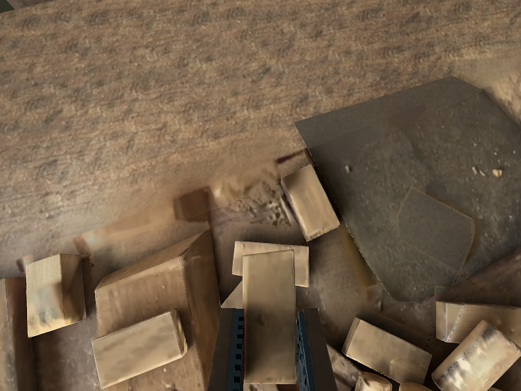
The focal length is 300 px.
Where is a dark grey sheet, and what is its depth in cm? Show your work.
Pixel: (439, 164)
Opposite edges: (391, 93), (482, 270)
Span in the image = √((482 - 391)² + (270 - 93)²) = 199 px
Actual span ≈ 13.9 cm
Depth = focal length × actual span / span in the image = 300 × 13.9 / 199 = 21.0 cm
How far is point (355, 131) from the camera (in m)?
0.22
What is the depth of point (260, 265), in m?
0.13
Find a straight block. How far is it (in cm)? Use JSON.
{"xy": [279, 337], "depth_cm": 12.6}
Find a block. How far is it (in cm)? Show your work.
Pixel: (387, 349)
Opposite edges: (378, 371), (396, 336)
Span in the image = √((396 - 378)² + (371 - 336)²) = 39 px
Actual span ≈ 2.3 cm
Depth = focal length × actual span / span in the image = 300 × 2.3 / 39 = 17.7 cm
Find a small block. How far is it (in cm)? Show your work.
Pixel: (64, 273)
Opposite edges: (50, 256), (57, 328)
Span in the image = √((57 - 50)² + (328 - 256)²) = 72 px
Actual span ≈ 4.1 cm
Depth = focal length × actual span / span in the image = 300 × 4.1 / 72 = 17.1 cm
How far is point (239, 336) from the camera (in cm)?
11.4
